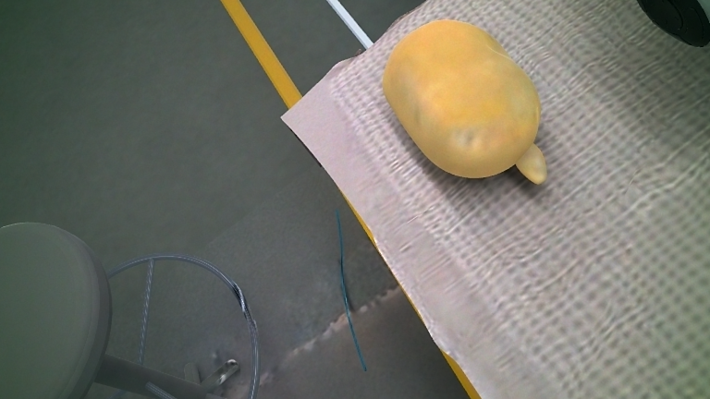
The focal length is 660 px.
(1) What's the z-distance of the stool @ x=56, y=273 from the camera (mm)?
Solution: 874 mm.
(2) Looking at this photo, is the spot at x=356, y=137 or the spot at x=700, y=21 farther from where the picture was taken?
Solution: The spot at x=356, y=137.
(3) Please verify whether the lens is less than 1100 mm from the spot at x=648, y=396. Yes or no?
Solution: Yes.
